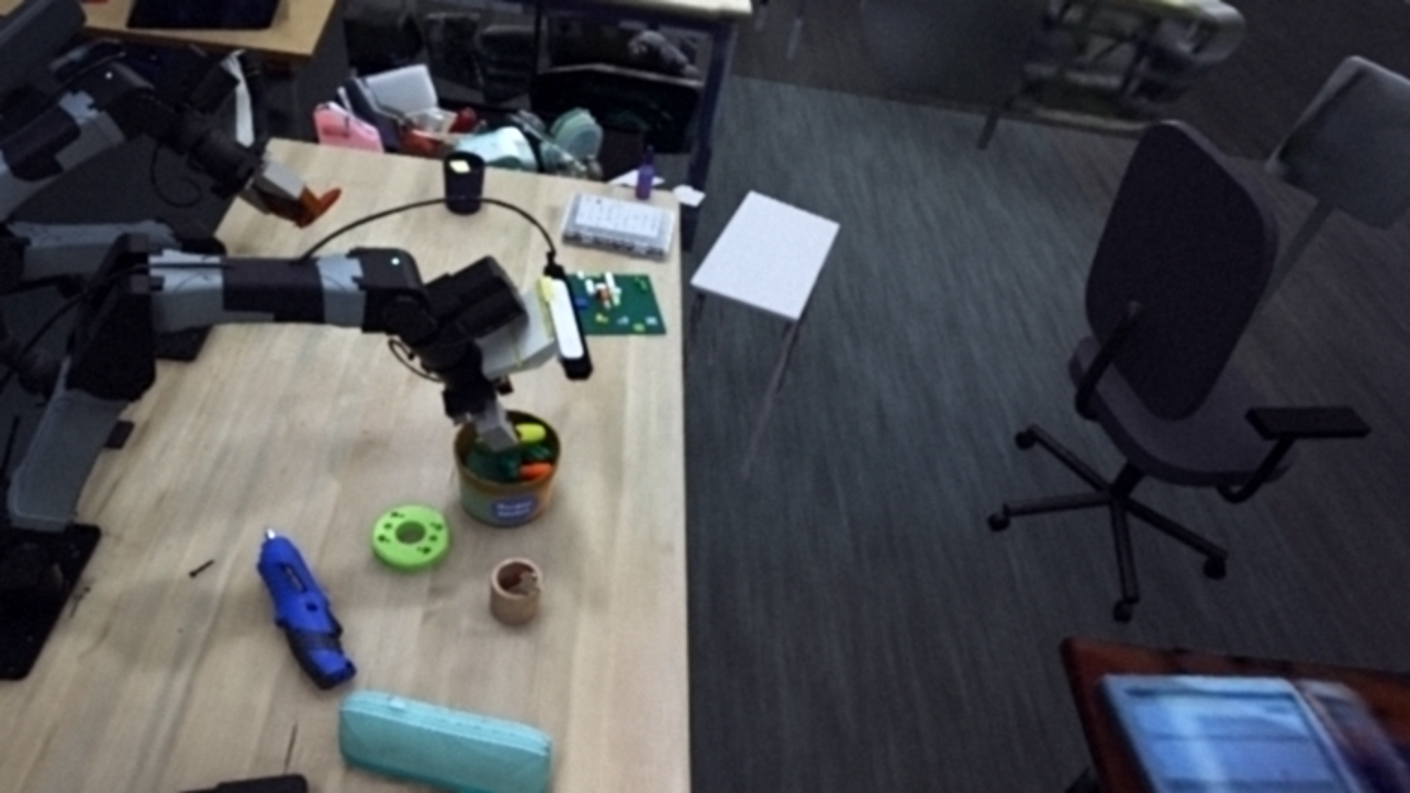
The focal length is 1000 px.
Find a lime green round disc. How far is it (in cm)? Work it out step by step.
Location: (414, 557)
Edges: (370, 538), (447, 538)
Apparent size = 447 - 370 = 77 px
Physical size ≈ 9.0 cm
Distance from the camera = focal length × physical size / apparent size = 1000 × 9.0 / 77 = 116.9 cm
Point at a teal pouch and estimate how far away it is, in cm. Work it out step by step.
Location: (436, 742)
Edges: (338, 724), (550, 772)
Apparent size = √((550 - 338)² + (772 - 724)²) = 217 px
Physical size ≈ 21.7 cm
Distance from the camera = focal length × physical size / apparent size = 1000 × 21.7 / 217 = 100.0 cm
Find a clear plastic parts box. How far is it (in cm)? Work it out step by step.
Location: (634, 221)
Edges: (565, 217), (669, 237)
Apparent size = √((669 - 565)² + (237 - 217)²) = 106 px
Physical size ≈ 18.7 cm
Distance from the camera = focal length × physical size / apparent size = 1000 × 18.7 / 106 = 176.4 cm
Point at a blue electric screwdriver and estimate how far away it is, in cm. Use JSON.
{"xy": [318, 656], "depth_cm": 106.9}
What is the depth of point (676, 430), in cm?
147.1
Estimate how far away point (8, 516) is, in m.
0.977
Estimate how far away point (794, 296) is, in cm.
226.0
